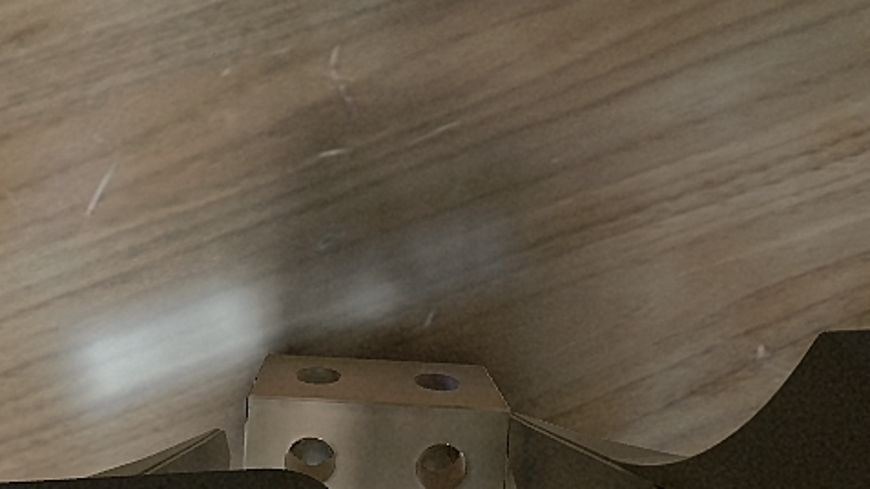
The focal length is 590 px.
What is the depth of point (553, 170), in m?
0.163
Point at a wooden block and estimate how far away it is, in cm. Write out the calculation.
Position in the image: (331, 427)
Endpoints: (244, 435), (508, 449)
Size in the image = √((508 − 244)² + (449 − 435)²) = 264 px
True size ≈ 6.1 cm
Depth = focal length × true size ÷ size in the image = 590 × 6.1 ÷ 264 = 13.6 cm
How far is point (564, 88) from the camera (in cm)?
16.2
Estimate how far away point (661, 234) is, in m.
0.165
